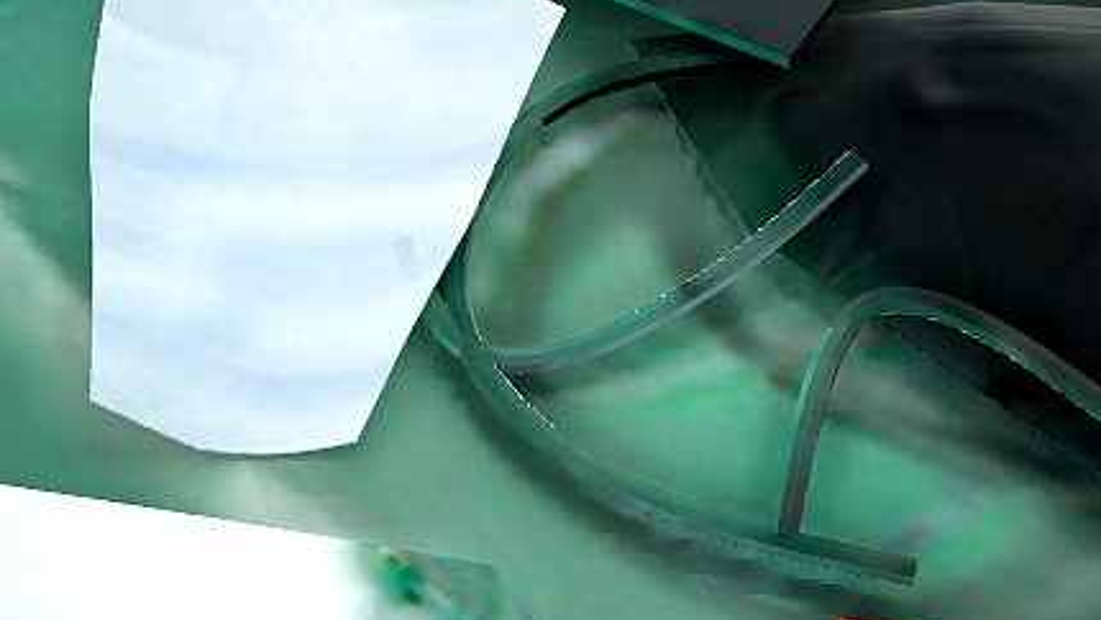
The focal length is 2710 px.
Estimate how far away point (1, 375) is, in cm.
48.9
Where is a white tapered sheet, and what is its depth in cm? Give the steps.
Location: (303, 195)
Opposite edges: (90, 97), (450, 258)
Apparent size = sqrt((450 - 90)^2 + (258 - 97)^2) = 394 px
True size: about 7.4 cm
Depth = focal length * true size / apparent size = 2710 * 7.4 / 394 = 50.9 cm
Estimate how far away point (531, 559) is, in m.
0.480
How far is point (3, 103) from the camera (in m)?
0.519
